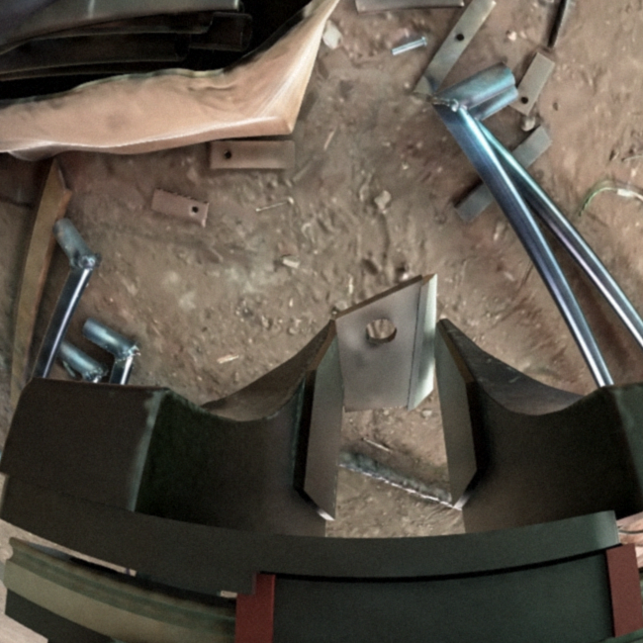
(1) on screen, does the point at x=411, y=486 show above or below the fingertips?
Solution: The point at x=411, y=486 appears below the fingertips in the photo.
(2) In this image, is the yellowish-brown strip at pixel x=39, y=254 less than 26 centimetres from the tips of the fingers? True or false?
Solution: False
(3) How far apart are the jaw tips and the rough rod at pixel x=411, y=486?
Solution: I estimate 32.7 centimetres.
